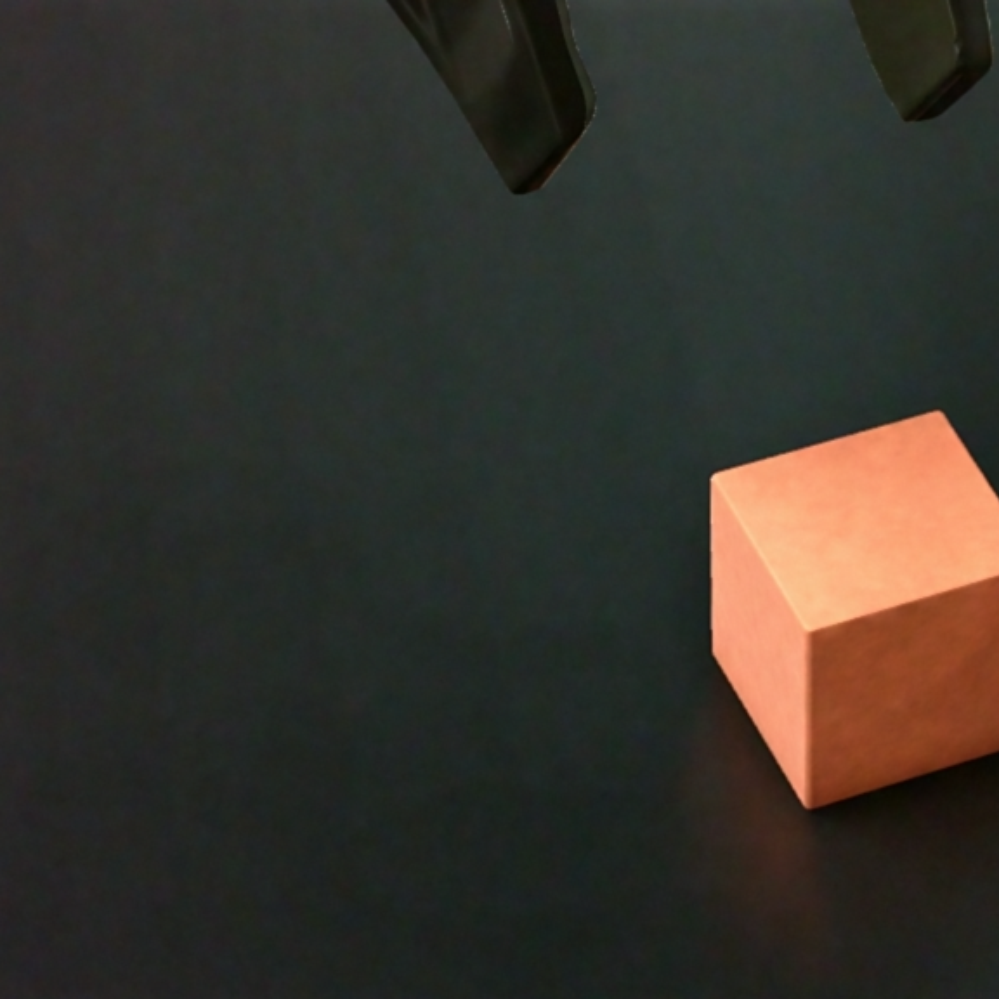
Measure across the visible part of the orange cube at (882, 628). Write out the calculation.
Real span ≈ 4.8 cm
Opposite edges: (824, 442), (927, 773)
Span in the image = √((927 − 824)² + (773 − 442)²) = 347 px
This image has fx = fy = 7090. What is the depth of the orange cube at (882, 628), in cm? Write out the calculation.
Distance = focal length × real span ÷ span in the image = 7090 × 4.8 ÷ 347 = 98.1 cm
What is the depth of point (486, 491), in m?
1.034
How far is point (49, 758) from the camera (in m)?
0.994
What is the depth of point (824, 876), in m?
0.977
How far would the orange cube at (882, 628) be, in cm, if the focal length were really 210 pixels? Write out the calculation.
Distance = focal length × real span ÷ span in the image = 210 × 4.8 ÷ 347 = 2.9 cm
